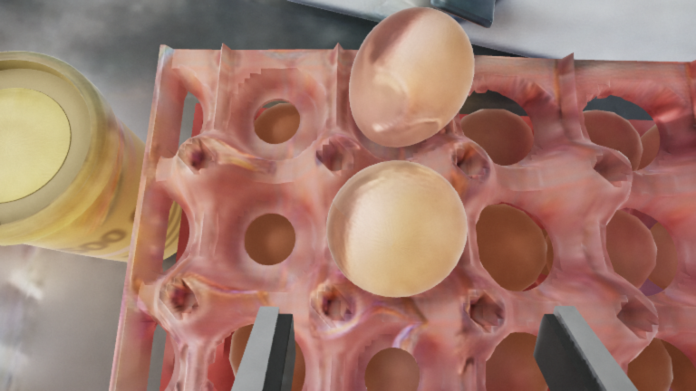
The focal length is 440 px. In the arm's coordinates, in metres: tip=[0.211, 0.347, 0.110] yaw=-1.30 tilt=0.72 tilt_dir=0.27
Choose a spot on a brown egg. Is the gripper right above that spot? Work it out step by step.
Brown egg: pixel (430, 66)
Where the gripper would land: (391, 322)
Gap right in the picture ≈ 0.011 m
Gap up in the picture ≈ 0.077 m
Picture right, in the arm's axes = (cos(yaw), sin(yaw)) = (cos(-1.30), sin(-1.30)) = (0.267, -0.964)
Picture up, in the arm's axes = (-sin(yaw), cos(yaw)) = (0.964, 0.267)
Move = gap right · picture right + gap up · picture up = 0.011 · (0.267, -0.964) + 0.077 · (0.964, 0.267) = (0.077, 0.010) m
New position = tip + move = (0.211, 0.347) + (0.077, 0.010) = (0.288, 0.357) m
Length of the move = √(0.077² + 0.010²) = 0.078 m
Lined up (within 0.02 m)? 0.078 ≥ 0.02, so no
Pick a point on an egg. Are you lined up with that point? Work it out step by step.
Egg: pixel (397, 205)
Where the gripper would land: (391, 322)
Gap right in the picture ≈ -0.001 m
Gap up in the picture ≈ 0.031 m
Picture right, in the arm's axes = (cos(yaw), sin(yaw)) = (cos(-1.30), sin(-1.30)) = (0.267, -0.964)
Picture up, in the arm's axes = (-sin(yaw), cos(yaw)) = (0.964, 0.267)
Move = gap right · picture right + gap up · picture up = -0.001 · (0.267, -0.964) + 0.031 · (0.964, 0.267) = (0.030, 0.009) m
New position = tip + move = (0.211, 0.347) + (0.030, 0.009) = (0.241, 0.356) m
Length of the move = √(0.030² + 0.009²) = 0.031 m
Lined up (within 0.02 m)? 0.031 ≥ 0.02, so no
